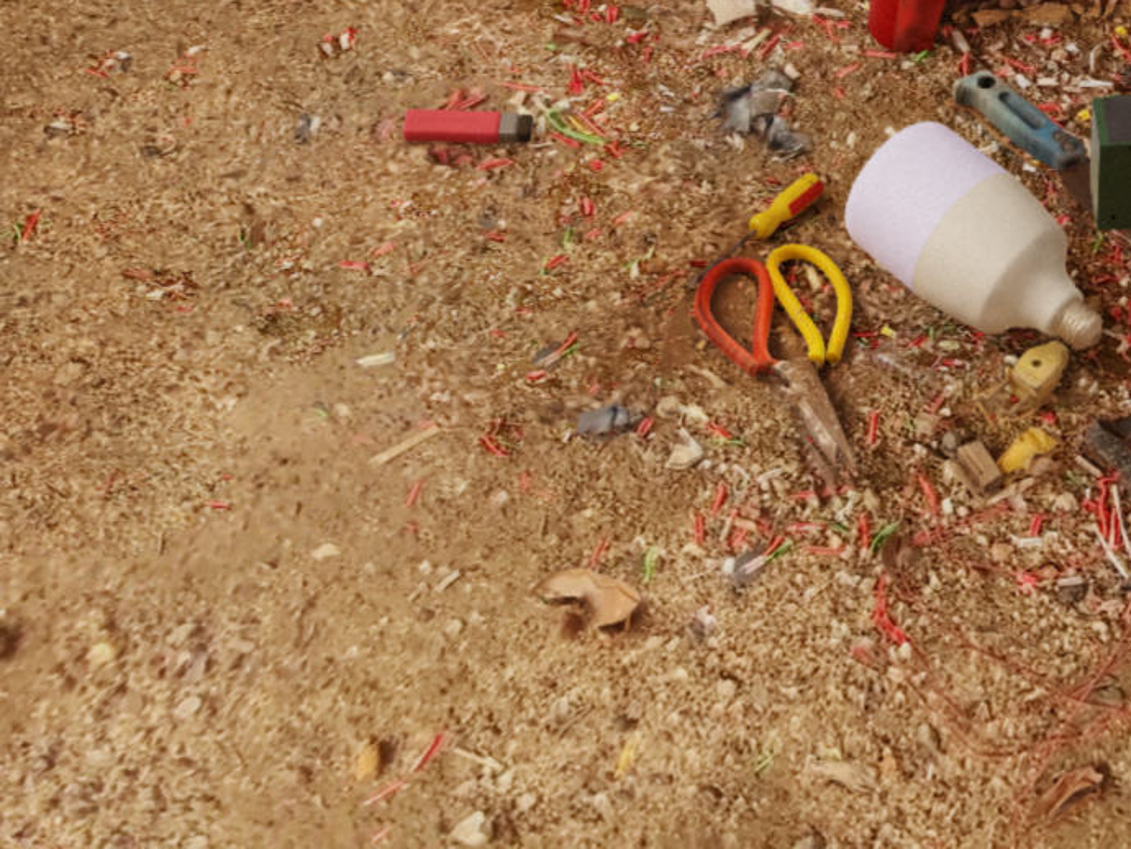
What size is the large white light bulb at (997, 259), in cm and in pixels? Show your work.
True span ≈ 18.0 cm
Endpoints: (868, 162), (1099, 335)
Span in the image = √((1099 − 868)² + (335 − 162)²) = 289 px
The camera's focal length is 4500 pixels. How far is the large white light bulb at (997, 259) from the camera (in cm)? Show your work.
Distance = focal length × true span ÷ span in the image = 4500 × 18.0 ÷ 289 = 280.3 cm
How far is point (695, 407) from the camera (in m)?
2.781
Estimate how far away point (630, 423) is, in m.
2.777
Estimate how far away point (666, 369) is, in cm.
280.8
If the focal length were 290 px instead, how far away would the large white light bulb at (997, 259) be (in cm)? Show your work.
Distance = focal length × true span ÷ span in the image = 290 × 18.0 ÷ 289 = 18.1 cm
